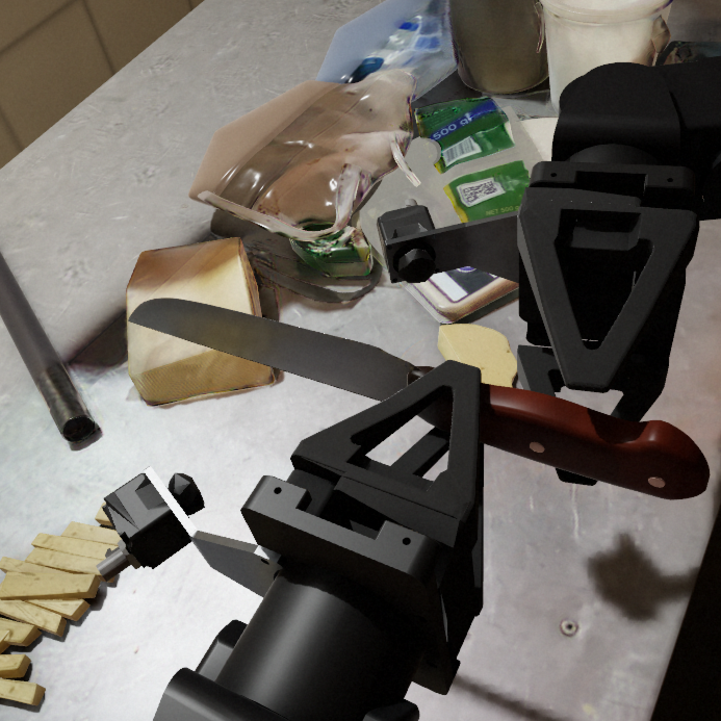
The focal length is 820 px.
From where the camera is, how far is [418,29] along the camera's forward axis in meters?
0.811

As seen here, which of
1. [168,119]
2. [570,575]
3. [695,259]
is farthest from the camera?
[168,119]

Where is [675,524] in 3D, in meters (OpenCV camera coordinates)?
(0.196, 0.102, 0.506)

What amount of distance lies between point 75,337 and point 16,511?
0.167 m

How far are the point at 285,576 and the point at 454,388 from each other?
0.094 metres

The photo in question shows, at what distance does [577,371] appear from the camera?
287mm

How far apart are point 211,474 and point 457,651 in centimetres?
32.4

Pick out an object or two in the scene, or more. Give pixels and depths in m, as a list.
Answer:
- brownish plastic bag (340, 139): 0.714 m
- light blue packet (400, 25): 0.822 m
- pale yellow stick (54, 586): 0.525 m
- knife (631, 457): 0.292 m
- dark gray tube (54, 393): 0.621 m

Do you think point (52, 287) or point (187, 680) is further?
point (52, 287)

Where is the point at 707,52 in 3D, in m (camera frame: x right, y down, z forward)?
(0.320, -0.283, 0.750)

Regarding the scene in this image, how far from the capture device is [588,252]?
315mm

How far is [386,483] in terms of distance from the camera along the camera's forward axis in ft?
0.873

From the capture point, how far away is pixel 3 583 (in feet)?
1.747

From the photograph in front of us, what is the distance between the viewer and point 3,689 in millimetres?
493

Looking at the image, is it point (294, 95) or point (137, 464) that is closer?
point (137, 464)

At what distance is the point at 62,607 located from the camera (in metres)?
0.521

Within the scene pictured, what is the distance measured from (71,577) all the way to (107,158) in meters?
0.493

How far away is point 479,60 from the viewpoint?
32.05 inches
